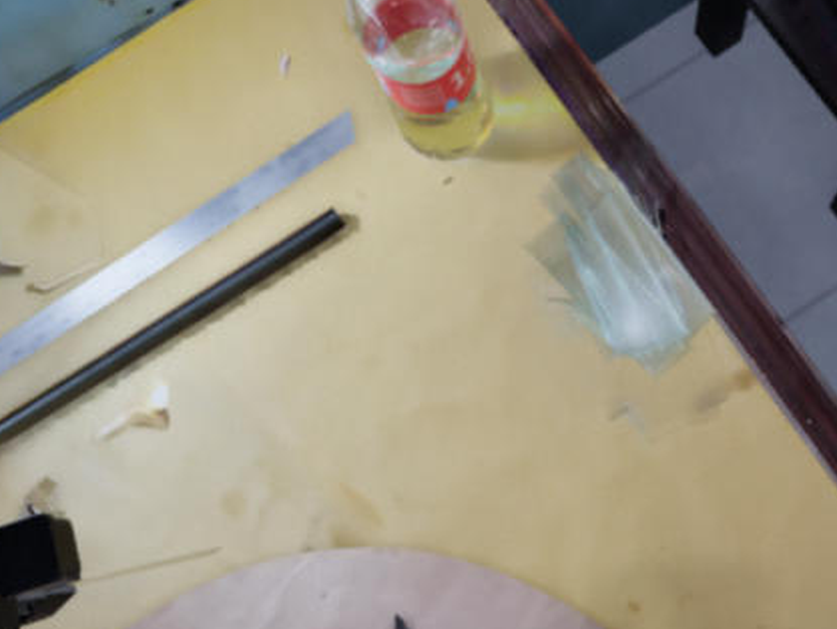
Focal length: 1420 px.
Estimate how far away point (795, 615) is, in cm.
117.6
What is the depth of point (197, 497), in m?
1.200
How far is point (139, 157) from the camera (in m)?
1.264
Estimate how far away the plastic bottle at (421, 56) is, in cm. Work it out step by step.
True size ≈ 7.7 cm
Opposite edges: (375, 71), (469, 41)
Size in pixels = √((469 − 375)² + (71 − 41)²) = 99 px
Distance from the camera = focal length × true size ÷ size in pixels = 1420 × 7.7 ÷ 99 = 110.4 cm
